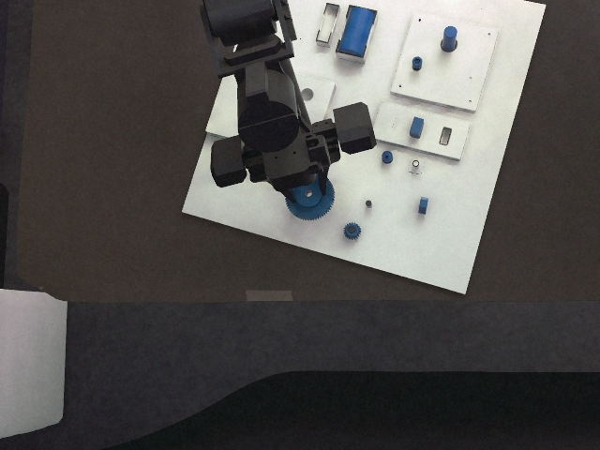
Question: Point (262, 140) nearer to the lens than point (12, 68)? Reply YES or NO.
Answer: YES.

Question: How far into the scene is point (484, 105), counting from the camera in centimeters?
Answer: 83.9 cm.

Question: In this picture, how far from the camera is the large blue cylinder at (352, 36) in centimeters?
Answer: 84.6 cm.

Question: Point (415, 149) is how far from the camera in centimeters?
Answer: 84.1 cm.

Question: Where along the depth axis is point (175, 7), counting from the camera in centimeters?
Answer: 93.9 cm.

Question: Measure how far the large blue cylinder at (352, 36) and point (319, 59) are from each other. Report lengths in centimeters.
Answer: 6.0 cm.

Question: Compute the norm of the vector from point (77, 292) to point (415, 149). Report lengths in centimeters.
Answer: 49.4 cm.

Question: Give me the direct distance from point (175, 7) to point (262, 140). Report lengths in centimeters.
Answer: 41.8 cm.

